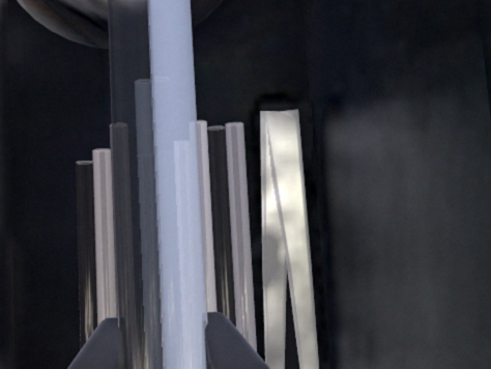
Relative to the jaws and in their own frame, the straw @ (172, 4) is 0.00 metres right, 0.05 metres up and 0.02 metres forward.
Centering the claw on the spot at (427, 363) means moving it 0.05 metres right and 0.03 metres down.
Measured left/right from the fingertips, the spot at (13, 103) sits 0.05 metres left.
Ignoring sideways offset, the tweezers @ (287, 159) are ahead of the fingertips along the gripper's axis by 0.14 metres.
